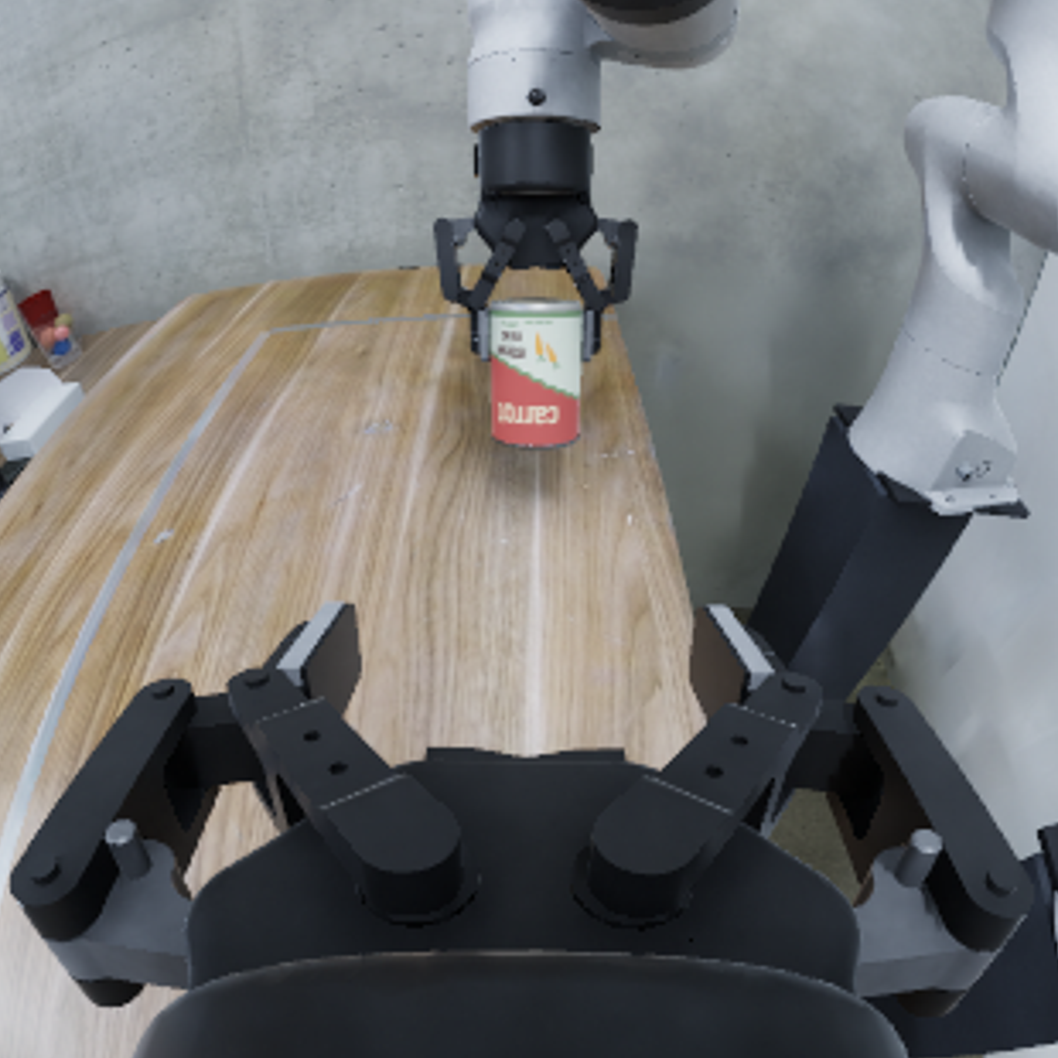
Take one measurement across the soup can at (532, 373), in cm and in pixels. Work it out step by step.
Real size ≈ 6.0 cm
Opposite edges: (492, 373), (580, 373)
Size in the image = 580 − 492 = 88 px
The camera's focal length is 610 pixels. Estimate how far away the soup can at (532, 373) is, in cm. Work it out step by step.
Depth = focal length × real size / size in the image = 610 × 6.0 / 88 = 41.6 cm
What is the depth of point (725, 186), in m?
0.759
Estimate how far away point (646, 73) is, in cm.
63.2
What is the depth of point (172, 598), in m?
0.432
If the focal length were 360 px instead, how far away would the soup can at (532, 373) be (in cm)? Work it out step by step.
Depth = focal length × real size / size in the image = 360 × 6.0 / 88 = 24.5 cm
